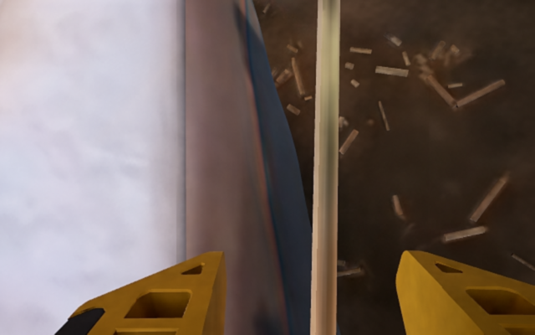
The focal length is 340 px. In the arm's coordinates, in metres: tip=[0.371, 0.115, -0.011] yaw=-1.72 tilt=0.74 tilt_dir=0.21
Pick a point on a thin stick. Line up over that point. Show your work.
Thin stick: pixel (322, 156)
Where the gripper would land: (320, 254)
Error right in the picture ~ 0.001 m
Error up in the picture ~ 0.032 m
Picture right, in the arm's axes = (cos(yaw), sin(yaw)) = (cos(-1.72), sin(-1.72)) = (-0.149, -0.989)
Picture up, in the arm's axes = (-sin(yaw), cos(yaw)) = (0.989, -0.149)
Move = error right * picture right + error up * picture up = 0.001 * (-0.149, -0.989) + 0.032 * (0.989, -0.149) = (0.031, -0.006) m
Target = tip + move = (0.371, 0.115) + (0.031, -0.006) = (0.402, 0.109) m
Distance to move = sqrt(0.031**2 + (-0.006)**2) = 0.032 m
Lined up before the move (within 0.02 m)? 0.032 >= 0.02, so no
